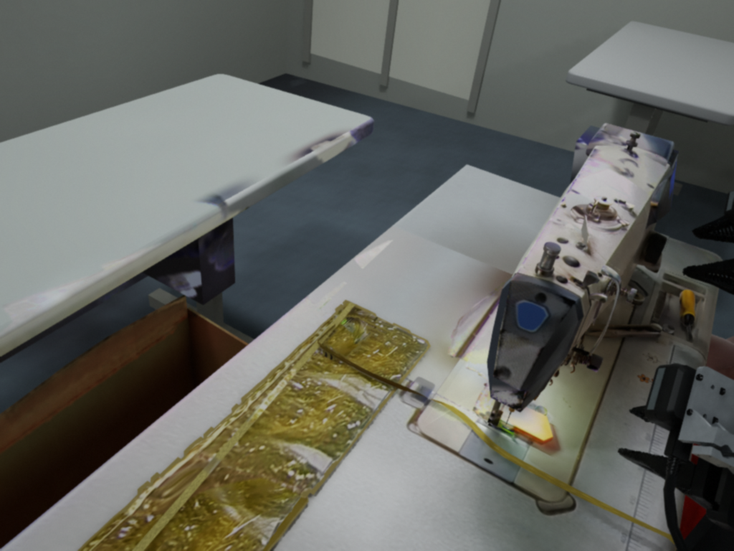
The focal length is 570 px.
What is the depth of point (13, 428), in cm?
82.7
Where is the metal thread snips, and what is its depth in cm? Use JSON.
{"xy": [611, 331], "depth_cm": 82.6}
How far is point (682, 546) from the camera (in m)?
0.352
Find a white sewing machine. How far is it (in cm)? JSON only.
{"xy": [545, 359], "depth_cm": 55.2}
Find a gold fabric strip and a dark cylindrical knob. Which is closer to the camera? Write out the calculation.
Gold fabric strip: pixel (255, 477), depth ≈ 58.1 cm
Dark cylindrical knob: pixel (651, 245), depth ≈ 82.1 cm
Compare the depths: 58.1 < 82.1
Answer: gold fabric strip
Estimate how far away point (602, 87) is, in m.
1.921
